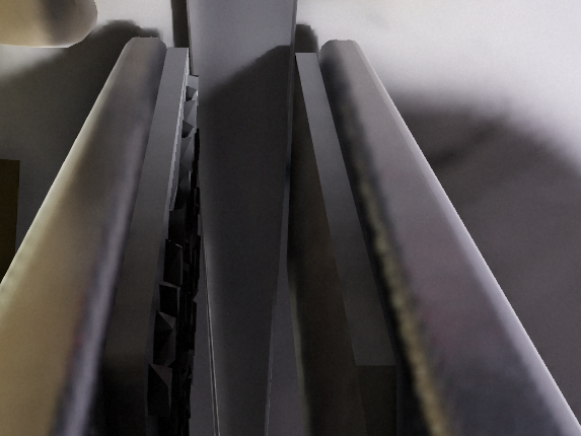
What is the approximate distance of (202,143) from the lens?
0.297 ft

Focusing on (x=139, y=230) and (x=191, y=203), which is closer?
(x=139, y=230)

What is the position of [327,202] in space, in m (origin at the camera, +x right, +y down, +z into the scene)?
(0.002, -0.001, 0.059)

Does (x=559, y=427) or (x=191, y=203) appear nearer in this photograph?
(x=559, y=427)

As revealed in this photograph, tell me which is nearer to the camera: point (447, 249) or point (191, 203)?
point (447, 249)

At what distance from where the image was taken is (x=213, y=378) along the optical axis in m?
0.093

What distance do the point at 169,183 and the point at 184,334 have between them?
0.046 feet

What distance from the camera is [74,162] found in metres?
0.060

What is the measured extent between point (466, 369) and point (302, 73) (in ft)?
0.145

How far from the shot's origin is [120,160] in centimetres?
6.1

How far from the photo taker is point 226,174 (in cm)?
9.1

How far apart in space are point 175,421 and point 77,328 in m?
0.011

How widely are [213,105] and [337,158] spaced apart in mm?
29

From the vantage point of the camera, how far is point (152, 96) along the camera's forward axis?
0.073 m

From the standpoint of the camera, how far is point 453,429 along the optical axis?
1.53 inches

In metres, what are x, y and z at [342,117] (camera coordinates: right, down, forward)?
(0.004, -0.008, 0.071)

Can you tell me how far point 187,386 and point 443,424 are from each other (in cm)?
3.7

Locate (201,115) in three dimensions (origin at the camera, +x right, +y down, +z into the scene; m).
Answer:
(-0.009, -0.010, 0.090)

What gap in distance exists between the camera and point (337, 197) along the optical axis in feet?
0.196

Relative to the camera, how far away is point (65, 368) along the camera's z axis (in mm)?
41
